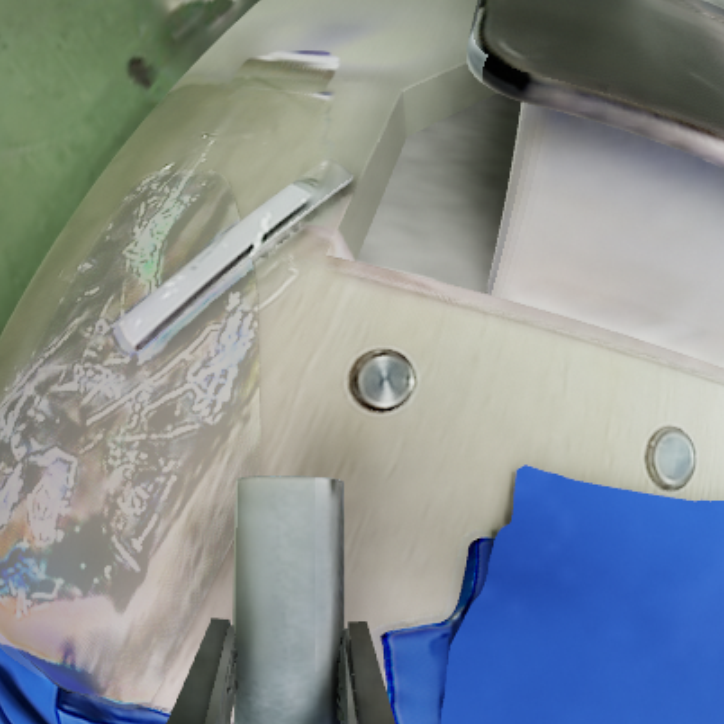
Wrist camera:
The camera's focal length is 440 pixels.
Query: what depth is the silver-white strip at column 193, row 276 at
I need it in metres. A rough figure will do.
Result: 0.18 m.
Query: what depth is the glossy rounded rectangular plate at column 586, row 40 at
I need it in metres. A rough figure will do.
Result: 0.08 m.
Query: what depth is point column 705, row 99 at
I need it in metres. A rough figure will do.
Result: 0.07 m.
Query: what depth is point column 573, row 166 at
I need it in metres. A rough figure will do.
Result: 0.12 m.
